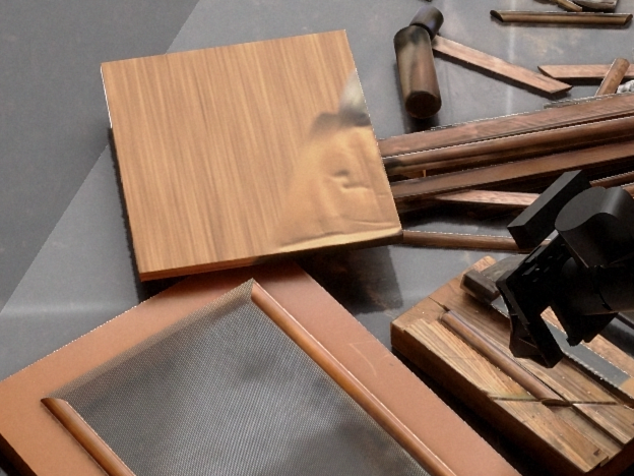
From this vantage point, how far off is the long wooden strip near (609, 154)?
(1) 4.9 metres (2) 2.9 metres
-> (2)
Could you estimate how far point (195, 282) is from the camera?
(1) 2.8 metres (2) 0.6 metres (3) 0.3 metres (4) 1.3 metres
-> (1)
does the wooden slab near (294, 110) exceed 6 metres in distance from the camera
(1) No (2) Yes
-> (1)
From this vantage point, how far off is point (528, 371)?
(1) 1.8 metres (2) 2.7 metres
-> (2)
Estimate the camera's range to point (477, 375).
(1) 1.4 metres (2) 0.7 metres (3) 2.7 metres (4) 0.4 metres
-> (3)
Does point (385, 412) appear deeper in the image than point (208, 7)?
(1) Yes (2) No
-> (2)
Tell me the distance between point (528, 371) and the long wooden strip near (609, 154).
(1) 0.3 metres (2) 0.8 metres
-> (1)
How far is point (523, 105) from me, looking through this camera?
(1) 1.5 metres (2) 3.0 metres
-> (2)
